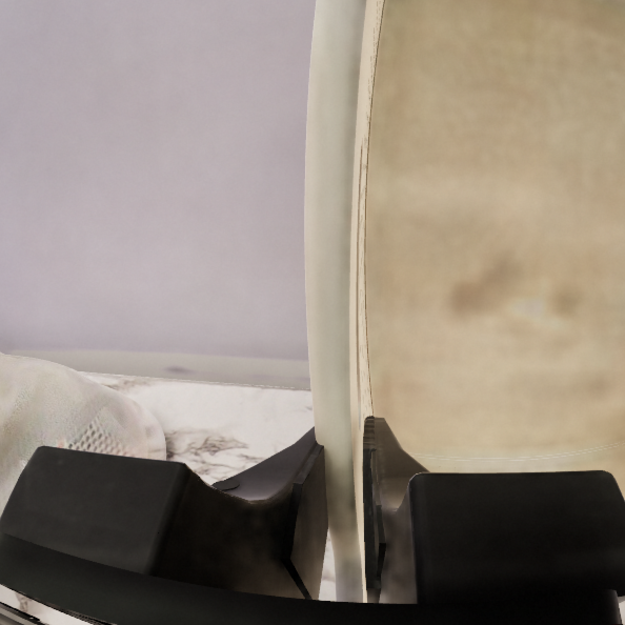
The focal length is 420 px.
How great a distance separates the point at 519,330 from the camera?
25.3 cm

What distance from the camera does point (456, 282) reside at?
0.246 meters

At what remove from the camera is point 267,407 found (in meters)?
0.366

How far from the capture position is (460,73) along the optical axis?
0.654 feet

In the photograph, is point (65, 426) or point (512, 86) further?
point (65, 426)

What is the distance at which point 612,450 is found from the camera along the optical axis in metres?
0.271

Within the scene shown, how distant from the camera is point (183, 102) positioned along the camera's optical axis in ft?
1.006

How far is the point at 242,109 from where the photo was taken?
30.4 cm

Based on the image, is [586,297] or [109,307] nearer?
[586,297]

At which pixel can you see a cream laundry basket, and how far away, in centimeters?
(539, 196), 21.9 centimeters

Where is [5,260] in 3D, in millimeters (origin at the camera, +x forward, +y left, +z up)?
(422, 371, 75)

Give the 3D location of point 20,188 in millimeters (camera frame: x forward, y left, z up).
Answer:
(368, 310, 139)

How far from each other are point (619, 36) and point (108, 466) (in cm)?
30.2

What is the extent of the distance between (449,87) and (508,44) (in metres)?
0.045

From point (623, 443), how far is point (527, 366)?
12.9cm

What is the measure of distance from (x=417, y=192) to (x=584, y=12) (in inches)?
6.22

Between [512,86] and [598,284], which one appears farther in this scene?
[598,284]

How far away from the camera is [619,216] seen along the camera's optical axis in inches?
8.43
